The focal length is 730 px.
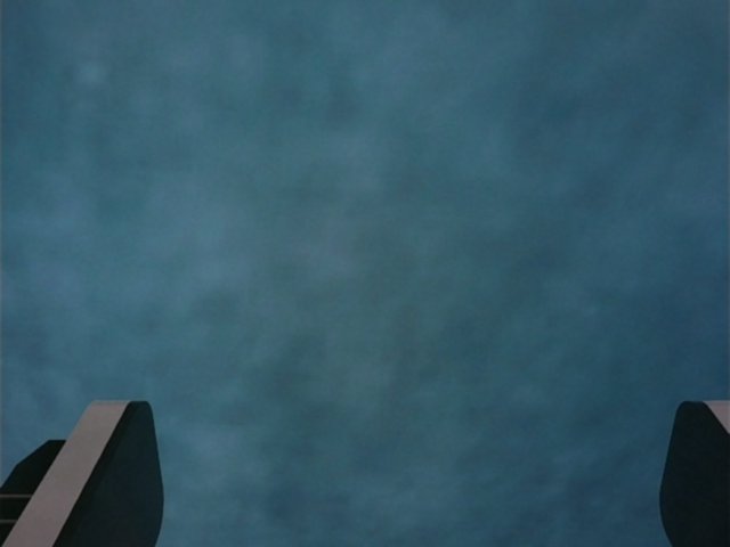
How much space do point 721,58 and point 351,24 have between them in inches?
3.22

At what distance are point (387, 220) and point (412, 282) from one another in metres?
0.02

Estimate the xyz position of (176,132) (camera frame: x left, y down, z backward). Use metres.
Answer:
(0.043, -0.032, -0.168)

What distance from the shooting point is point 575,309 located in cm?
18.7

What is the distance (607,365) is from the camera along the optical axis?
0.19 meters

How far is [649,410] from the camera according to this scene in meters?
0.20

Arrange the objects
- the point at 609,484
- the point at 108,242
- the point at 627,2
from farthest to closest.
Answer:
the point at 609,484 → the point at 108,242 → the point at 627,2

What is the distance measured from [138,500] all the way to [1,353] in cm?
11.8

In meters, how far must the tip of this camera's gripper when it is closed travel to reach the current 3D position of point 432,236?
0.08

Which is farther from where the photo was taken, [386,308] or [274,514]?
[274,514]

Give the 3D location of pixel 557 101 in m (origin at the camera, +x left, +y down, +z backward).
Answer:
(-0.043, -0.039, -0.165)

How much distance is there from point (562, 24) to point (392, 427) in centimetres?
11.1

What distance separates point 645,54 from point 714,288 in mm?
63

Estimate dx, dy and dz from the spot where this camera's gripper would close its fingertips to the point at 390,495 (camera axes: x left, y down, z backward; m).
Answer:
(-0.001, 0.039, -0.107)

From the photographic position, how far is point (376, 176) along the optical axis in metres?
0.17

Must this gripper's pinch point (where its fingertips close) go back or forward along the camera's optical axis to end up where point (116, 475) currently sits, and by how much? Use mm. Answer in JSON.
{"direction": "back", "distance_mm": 18}

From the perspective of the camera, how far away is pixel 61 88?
0.16m

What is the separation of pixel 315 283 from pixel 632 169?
0.264 ft

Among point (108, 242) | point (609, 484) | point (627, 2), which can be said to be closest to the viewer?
point (627, 2)

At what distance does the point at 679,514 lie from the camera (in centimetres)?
10.0

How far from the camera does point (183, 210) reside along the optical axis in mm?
176

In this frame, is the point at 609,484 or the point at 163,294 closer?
the point at 163,294

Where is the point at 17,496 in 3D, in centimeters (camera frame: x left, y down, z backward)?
(4.0, 2.6, -8.5)

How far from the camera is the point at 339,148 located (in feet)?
0.56

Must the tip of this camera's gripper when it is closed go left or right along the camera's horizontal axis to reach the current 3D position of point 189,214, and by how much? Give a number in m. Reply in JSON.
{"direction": "left", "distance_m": 0.049}

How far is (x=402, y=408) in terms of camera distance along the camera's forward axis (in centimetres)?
19.9
